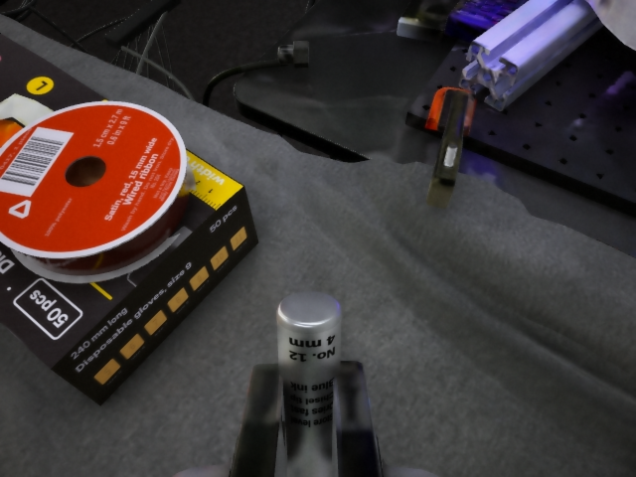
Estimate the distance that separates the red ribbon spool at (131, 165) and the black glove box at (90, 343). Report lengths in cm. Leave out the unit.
8.9
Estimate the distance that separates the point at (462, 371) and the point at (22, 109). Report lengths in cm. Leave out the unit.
30.1
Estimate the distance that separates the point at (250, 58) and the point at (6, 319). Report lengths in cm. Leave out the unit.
142.9
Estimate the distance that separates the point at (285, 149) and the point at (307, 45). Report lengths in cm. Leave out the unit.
9.0
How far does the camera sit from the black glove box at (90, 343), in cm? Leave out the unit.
23.7
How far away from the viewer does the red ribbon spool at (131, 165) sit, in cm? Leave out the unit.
25.3
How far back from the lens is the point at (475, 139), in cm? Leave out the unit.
35.8
